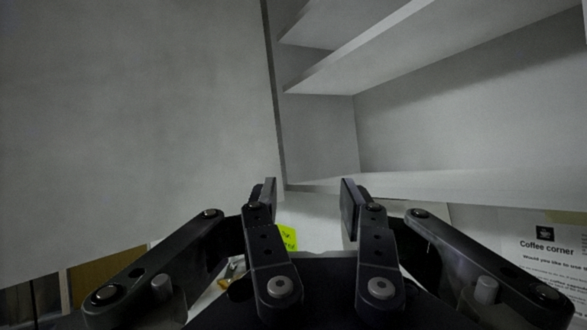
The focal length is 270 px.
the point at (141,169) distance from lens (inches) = 16.1
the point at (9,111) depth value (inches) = 11.7
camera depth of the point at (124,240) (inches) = 14.9
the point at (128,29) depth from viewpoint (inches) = 16.3
